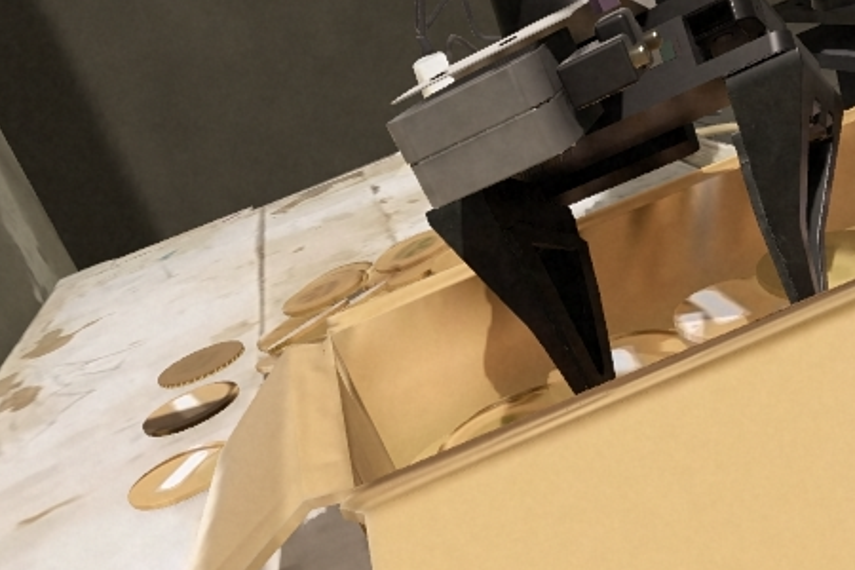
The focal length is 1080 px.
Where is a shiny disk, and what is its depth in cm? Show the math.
Position in the image: (177, 415)
Edge pixels: (142, 429), (239, 388)
Size in the image = sqrt((239 - 142)**2 + (429 - 388)**2) = 105 px
Real size ~ 5.5 cm
Distance from the camera = focal length * real size / size in the image = 1080 * 5.5 / 105 = 56.6 cm
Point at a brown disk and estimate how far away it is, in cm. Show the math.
Position in the image: (173, 377)
Edge pixels: (159, 385), (242, 344)
Size in the image = sqrt((242 - 159)**2 + (385 - 344)**2) = 93 px
Real size ~ 5.4 cm
Distance from the camera = focal length * real size / size in the image = 1080 * 5.4 / 93 = 62.7 cm
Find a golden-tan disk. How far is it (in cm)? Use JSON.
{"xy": [420, 246], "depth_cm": 68.7}
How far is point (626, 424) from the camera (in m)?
0.247
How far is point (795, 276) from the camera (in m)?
0.302
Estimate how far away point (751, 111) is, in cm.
28.5
